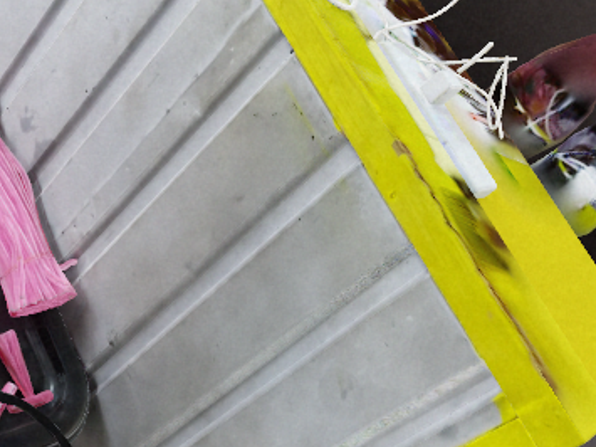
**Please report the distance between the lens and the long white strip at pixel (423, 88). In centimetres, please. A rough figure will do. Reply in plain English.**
The long white strip at pixel (423, 88) lies at roughly 81 centimetres from the camera.

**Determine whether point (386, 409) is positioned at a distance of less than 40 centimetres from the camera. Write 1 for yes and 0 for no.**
0

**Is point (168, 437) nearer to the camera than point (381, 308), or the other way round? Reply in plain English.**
In the comparison between point (381, 308) and point (168, 437), the closer to the camera is point (381, 308).

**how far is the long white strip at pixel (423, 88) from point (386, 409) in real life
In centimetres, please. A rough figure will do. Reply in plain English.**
In the real scene, point (386, 409) and the long white strip at pixel (423, 88) are separated by 29 centimetres, point to point.

